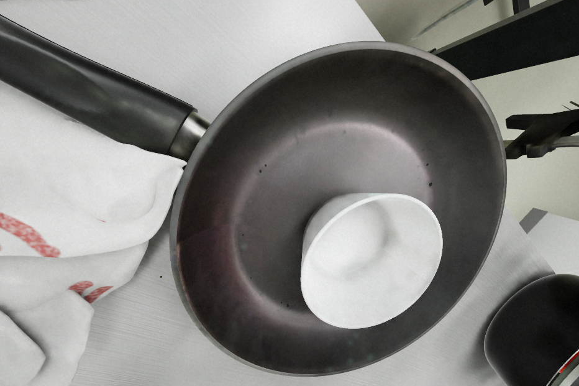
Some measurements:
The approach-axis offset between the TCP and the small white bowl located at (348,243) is 5.6 in.
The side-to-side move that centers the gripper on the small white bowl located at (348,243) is 1.7 in to the right.
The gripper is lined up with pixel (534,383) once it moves 13.2 in to the right and 9.3 in down.
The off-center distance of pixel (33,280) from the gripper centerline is 6.9 in to the left.
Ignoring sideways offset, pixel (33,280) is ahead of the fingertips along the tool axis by 1.8 in.
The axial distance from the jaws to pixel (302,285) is 2.6 in.
